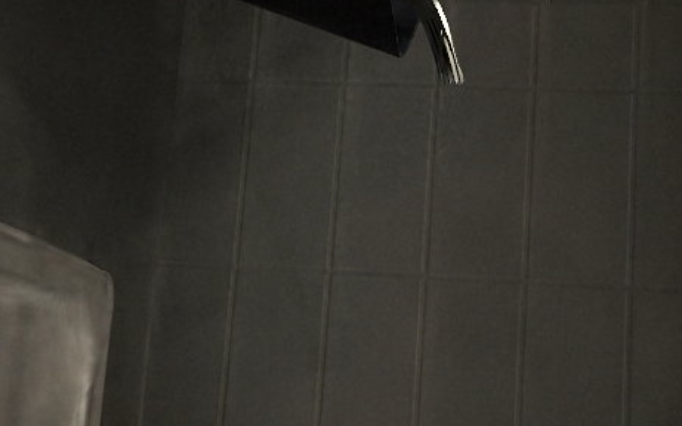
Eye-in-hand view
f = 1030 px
The vector from the surface at (530,289) to the surface at (306,361) has a length of 11.5 cm.
The steel fork at (425,12) lies at roughly 35.2 cm from the camera.
Looking at the surface at (30,195) and the surface at (267,259), the camera sits closer to the surface at (30,195).
From the viewpoint of this photo, the surface at (306,361) is 50.6 cm away.
Taking depth into account, the surface at (267,259) and the steel fork at (425,12) are 20.2 cm apart.
Seen from the camera, the surface at (435,401) lies at a depth of 49.3 cm.
